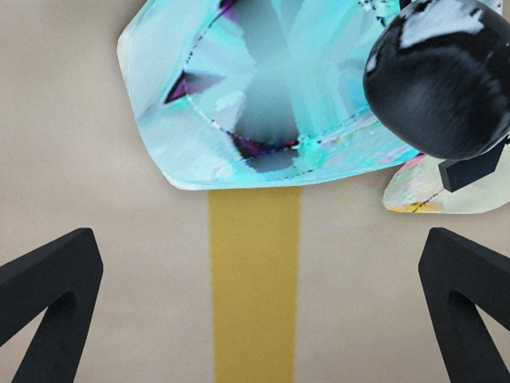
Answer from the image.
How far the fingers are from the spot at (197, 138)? 0.09 m.
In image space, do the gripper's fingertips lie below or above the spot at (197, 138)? Below.
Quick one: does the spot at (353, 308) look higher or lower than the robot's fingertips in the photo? Lower.
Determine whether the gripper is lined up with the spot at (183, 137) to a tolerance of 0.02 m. No.
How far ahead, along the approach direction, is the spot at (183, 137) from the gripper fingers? 0.09 m.
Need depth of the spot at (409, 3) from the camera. 0.15 m.
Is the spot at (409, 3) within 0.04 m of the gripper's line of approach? No.
